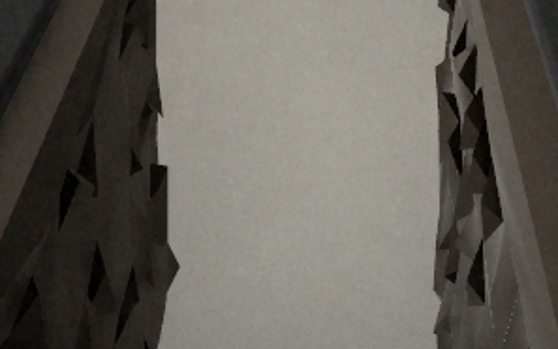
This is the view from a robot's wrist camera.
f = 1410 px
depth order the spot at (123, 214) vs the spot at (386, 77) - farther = the spot at (386, 77)
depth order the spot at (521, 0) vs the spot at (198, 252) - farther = the spot at (198, 252)
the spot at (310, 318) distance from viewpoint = 21.5 centimeters
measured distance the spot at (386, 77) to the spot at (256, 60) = 2.0 centimeters
